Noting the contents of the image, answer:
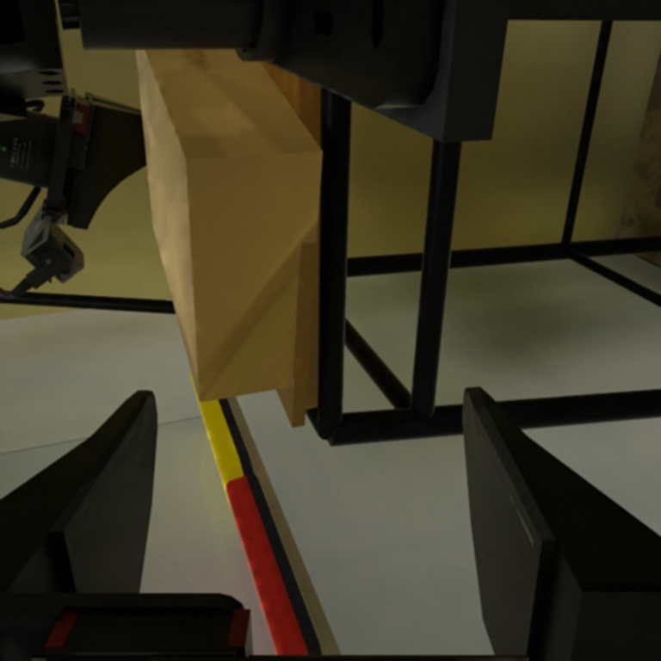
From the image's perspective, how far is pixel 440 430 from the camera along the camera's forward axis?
489 mm

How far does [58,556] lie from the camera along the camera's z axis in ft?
0.42

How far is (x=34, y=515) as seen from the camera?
0.13 meters

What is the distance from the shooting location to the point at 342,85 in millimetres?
162

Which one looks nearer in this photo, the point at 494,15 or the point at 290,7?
the point at 494,15

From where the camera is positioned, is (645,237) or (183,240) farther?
(645,237)

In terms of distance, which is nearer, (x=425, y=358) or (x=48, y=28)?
(x=48, y=28)

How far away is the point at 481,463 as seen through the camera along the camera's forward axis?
16.7 centimetres

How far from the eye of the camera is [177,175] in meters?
0.36

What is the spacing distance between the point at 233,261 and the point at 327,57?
210 mm

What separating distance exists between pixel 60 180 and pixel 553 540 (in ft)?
1.58

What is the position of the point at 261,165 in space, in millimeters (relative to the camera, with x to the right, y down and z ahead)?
(-36, -85, 341)

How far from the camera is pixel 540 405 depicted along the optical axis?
1.679ft

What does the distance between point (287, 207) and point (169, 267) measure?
154 mm

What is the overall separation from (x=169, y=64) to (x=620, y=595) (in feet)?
1.33

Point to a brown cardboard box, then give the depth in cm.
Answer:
[248, 322], 39.8 cm

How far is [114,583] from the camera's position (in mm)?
153

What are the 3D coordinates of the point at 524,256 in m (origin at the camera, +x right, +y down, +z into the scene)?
(0.256, -0.097, 0.875)
